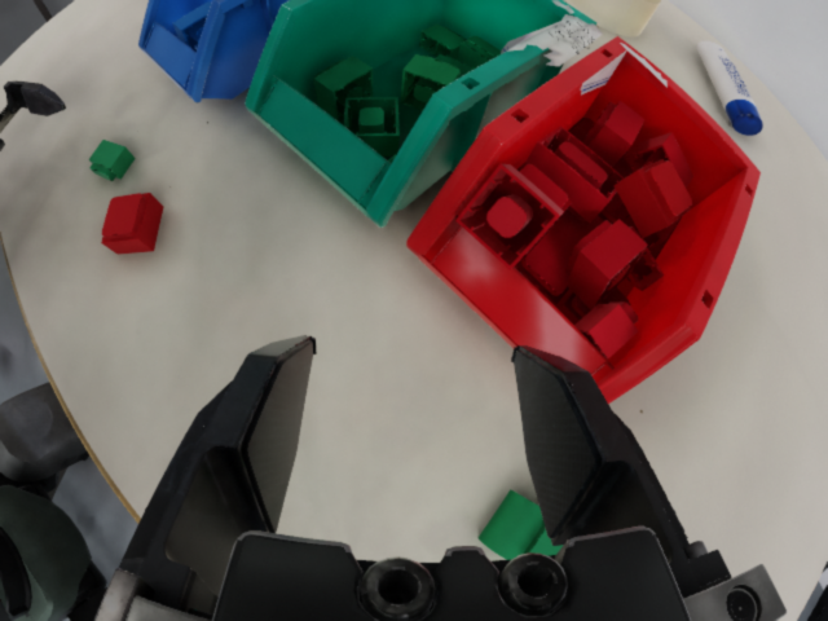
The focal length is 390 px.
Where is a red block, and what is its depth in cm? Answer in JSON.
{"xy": [510, 225], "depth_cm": 14.8}
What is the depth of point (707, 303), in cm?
12.9
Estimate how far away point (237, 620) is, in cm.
1.8
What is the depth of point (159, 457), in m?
0.17
